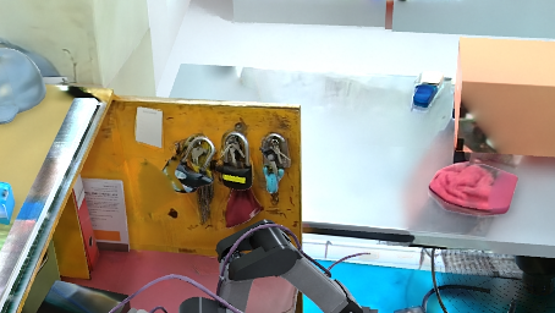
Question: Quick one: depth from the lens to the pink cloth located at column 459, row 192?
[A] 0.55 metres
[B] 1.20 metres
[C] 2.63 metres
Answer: C

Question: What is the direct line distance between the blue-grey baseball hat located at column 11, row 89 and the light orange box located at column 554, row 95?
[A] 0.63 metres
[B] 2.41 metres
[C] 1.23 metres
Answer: C

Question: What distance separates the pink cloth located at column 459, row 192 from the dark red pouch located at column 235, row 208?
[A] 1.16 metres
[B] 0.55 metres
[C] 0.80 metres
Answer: B

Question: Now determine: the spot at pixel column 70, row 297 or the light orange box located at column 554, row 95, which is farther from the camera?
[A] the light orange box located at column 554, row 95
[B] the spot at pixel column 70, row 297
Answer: A

